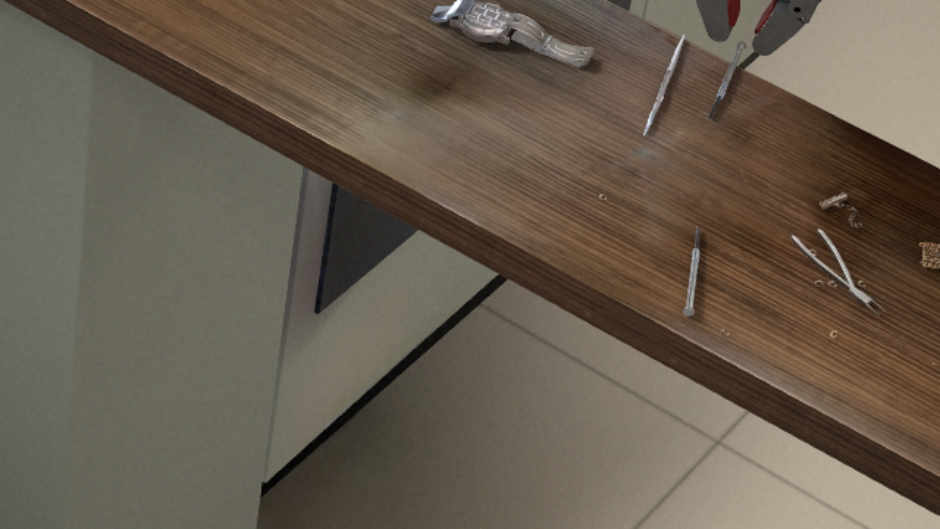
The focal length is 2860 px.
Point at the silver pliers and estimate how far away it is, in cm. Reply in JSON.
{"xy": [815, 260], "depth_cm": 218.9}
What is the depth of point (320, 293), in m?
2.992
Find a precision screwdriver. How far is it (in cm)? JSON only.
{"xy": [691, 296], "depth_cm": 213.6}
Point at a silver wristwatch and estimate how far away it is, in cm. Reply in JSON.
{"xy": [478, 16], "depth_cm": 234.0}
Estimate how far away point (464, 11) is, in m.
2.340
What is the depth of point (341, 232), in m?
2.959
